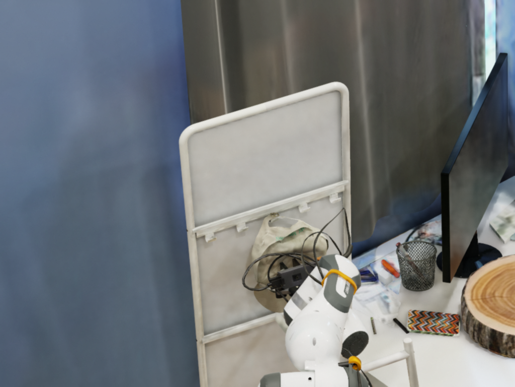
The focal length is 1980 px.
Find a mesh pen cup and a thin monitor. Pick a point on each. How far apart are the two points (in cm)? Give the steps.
Mesh pen cup: pixel (412, 280), depth ≈ 500.4 cm
Thin monitor: pixel (488, 164), depth ≈ 506.8 cm
Difference in the image plane ≈ 35.5 cm
Depth difference = 506.8 − 500.4 = 6.4 cm
Total distance = √(difference in the image plane² + depth difference²) = √(35.5² + 6.4²) = 36.1 cm
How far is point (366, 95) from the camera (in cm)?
483.9
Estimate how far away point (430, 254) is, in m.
5.032
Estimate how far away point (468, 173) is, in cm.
487.4
